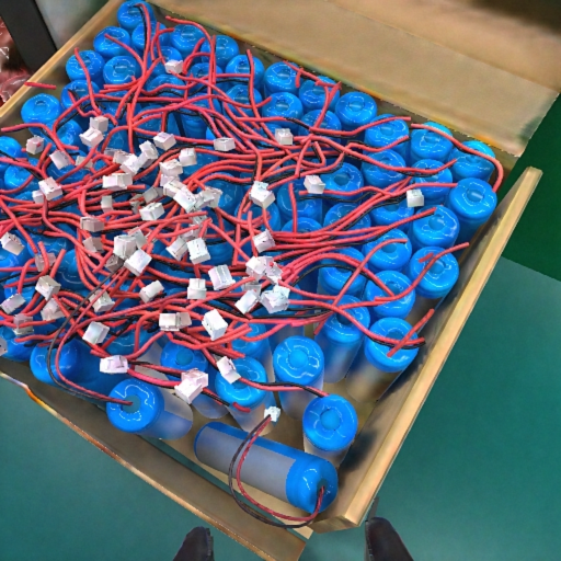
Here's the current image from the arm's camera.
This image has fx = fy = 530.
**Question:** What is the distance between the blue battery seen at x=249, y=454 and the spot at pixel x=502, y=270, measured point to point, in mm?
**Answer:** Around 157 mm.

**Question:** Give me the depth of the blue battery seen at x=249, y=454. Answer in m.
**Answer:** 0.198 m, roughly.

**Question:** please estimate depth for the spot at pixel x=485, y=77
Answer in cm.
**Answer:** Maybe 30.8 cm.

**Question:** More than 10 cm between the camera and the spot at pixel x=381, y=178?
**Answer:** yes

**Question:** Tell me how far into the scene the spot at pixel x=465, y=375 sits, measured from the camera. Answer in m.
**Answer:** Approximately 0.245 m.

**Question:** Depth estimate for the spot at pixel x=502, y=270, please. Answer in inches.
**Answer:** Somewhere near 10.5 in.

